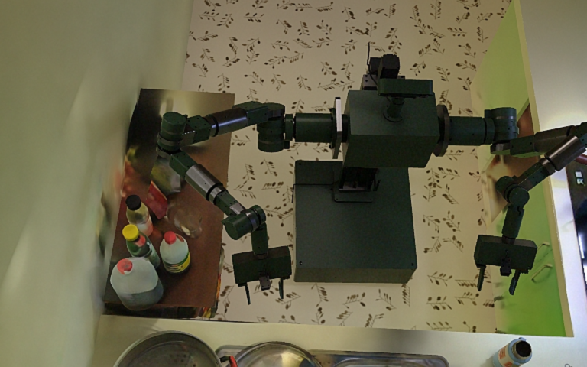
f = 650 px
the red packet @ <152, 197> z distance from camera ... 2.1m
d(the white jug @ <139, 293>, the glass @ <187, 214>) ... 0.4m
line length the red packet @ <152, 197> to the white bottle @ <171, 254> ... 0.3m
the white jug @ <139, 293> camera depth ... 1.9m
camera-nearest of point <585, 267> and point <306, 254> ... point <585, 267>
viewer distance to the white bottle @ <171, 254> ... 1.9m
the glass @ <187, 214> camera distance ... 2.2m
